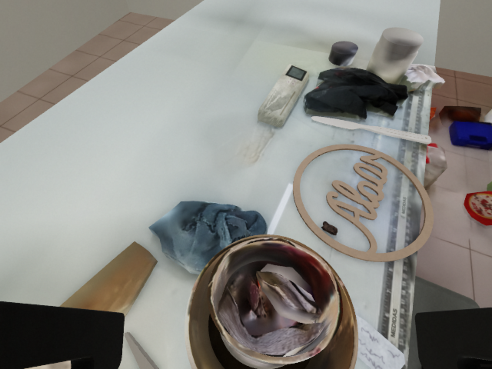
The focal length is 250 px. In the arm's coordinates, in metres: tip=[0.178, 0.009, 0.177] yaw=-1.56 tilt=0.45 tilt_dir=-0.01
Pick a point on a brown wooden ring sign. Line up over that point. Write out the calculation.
Brown wooden ring sign: at (371, 239)
Where the gripper would land: (254, 344)
Offset right in the picture: about 0.149 m
Offset up in the picture: about 0.109 m
Picture right, in the arm's axes = (cos(yaw), sin(yaw)) = (cos(-1.56), sin(-1.56)) = (0.011, -1.000)
Picture up, in the arm's axes = (-sin(yaw), cos(yaw)) = (1.000, 0.011)
Move = offset right * picture right + offset up * picture up = 0.149 * (0.011, -1.000) + 0.109 * (1.000, 0.011) = (0.111, -0.148) m
Goal = tip + move = (0.178, 0.009) + (0.111, -0.148) = (0.289, -0.139) m
Distance to move = sqrt(0.111^2 + (-0.148)^2) = 0.185 m
Lined up already (within 0.02 m)? 0.185 >= 0.02, so no
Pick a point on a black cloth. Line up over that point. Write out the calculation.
Black cloth: at (371, 96)
Where the gripper would land: (254, 344)
Offset right in the picture: about 0.211 m
Offset up in the picture: about 0.358 m
Picture right, in the arm's axes = (cos(yaw), sin(yaw)) = (cos(-1.56), sin(-1.56)) = (0.011, -1.000)
Picture up, in the arm's axes = (-sin(yaw), cos(yaw)) = (1.000, 0.011)
Move = offset right * picture right + offset up * picture up = 0.211 * (0.011, -1.000) + 0.358 * (1.000, 0.011) = (0.360, -0.207) m
Goal = tip + move = (0.178, 0.009) + (0.360, -0.207) = (0.538, -0.198) m
Distance to move = sqrt(0.360^2 + (-0.207)^2) = 0.415 m
Lined up already (within 0.02 m)? 0.415 >= 0.02, so no
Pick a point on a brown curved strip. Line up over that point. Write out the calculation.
Brown curved strip: at (104, 293)
Where the gripper would land: (254, 344)
Offset right in the picture: about -0.151 m
Offset up in the picture: about 0.047 m
Picture right, in the arm's axes = (cos(yaw), sin(yaw)) = (cos(-1.56), sin(-1.56)) = (0.011, -1.000)
Picture up, in the arm's axes = (-sin(yaw), cos(yaw)) = (1.000, 0.011)
Move = offset right * picture right + offset up * picture up = -0.151 * (0.011, -1.000) + 0.047 * (1.000, 0.011) = (0.045, 0.152) m
Goal = tip + move = (0.178, 0.009) + (0.045, 0.152) = (0.223, 0.161) m
Distance to move = sqrt(0.045^2 + 0.152^2) = 0.159 m
Lined up already (within 0.02 m)? 0.159 >= 0.02, so no
